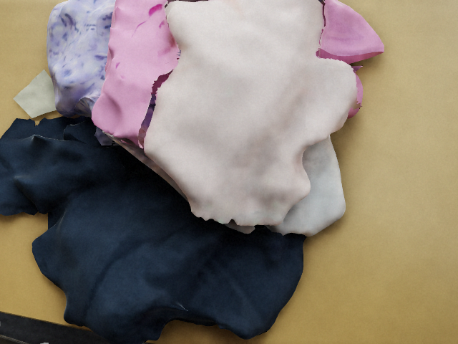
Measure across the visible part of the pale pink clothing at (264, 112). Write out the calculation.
True size ≈ 18.3 cm
Endpoints: (153, 112), (347, 112)
Size in pixels = 347 - 153 = 194 px
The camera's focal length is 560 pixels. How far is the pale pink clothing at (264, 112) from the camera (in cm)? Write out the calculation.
Depth = focal length · true size / size in pixels = 560 · 18.3 / 194 = 52.8 cm
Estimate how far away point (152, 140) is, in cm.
48.5
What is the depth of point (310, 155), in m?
0.550
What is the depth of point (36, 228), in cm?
61.3
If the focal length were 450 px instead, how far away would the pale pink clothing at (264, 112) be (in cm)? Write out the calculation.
Depth = focal length · true size / size in pixels = 450 · 18.3 / 194 = 42.4 cm
